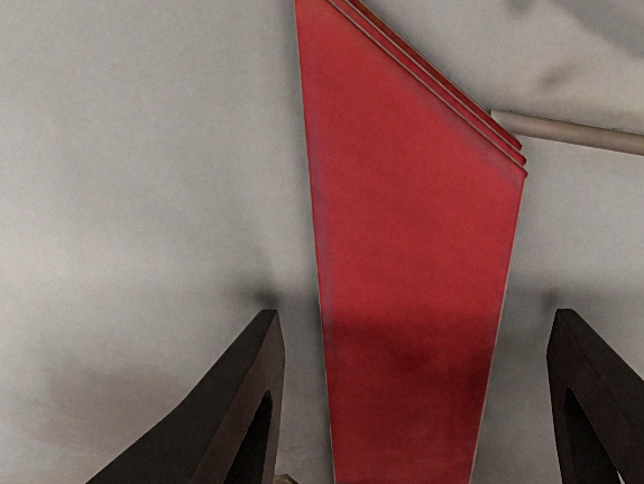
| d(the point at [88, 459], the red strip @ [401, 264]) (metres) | 0.12 |
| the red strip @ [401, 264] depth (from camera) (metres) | 0.11 |
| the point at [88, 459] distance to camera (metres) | 0.17 |
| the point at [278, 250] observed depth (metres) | 0.12 |
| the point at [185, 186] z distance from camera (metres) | 0.11 |
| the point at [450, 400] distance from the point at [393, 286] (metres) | 0.03 |
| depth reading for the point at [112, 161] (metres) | 0.11 |
